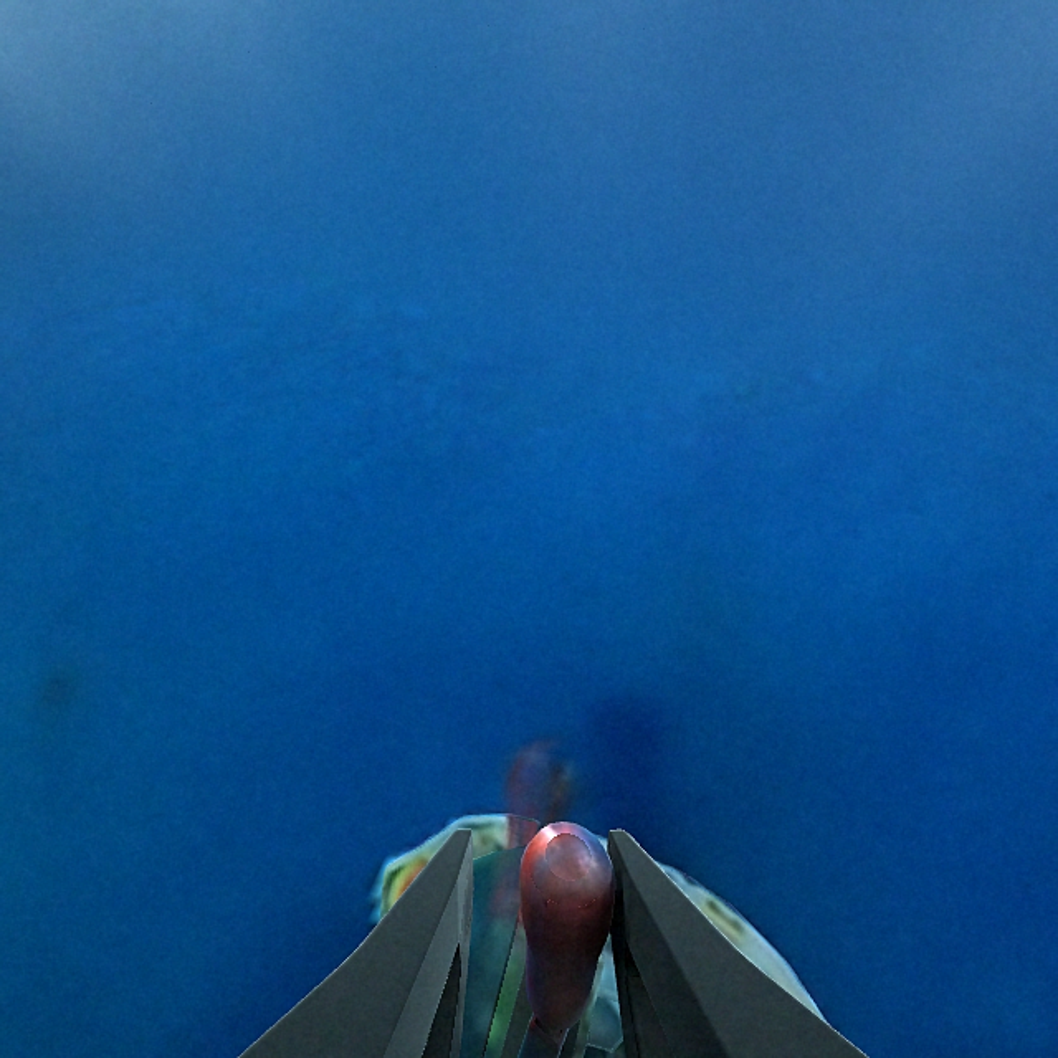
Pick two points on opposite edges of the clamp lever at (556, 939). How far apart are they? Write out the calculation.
Real size ~ 1.2 cm
Opposite edges: (525, 939), (606, 940)
Apparent size = sqrt((606 - 525)**2 + (940 - 939)**2) = 81 px
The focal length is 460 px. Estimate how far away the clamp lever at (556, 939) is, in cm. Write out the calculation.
Depth = focal length * real size / apparent size = 460 * 1.2 / 81 = 6.8 cm
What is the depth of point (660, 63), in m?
0.136
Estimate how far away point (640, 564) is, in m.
0.122
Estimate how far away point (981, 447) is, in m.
0.106
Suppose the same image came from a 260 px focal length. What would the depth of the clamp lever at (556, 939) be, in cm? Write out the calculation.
Depth = focal length * real size / apparent size = 260 * 1.2 / 81 = 3.9 cm
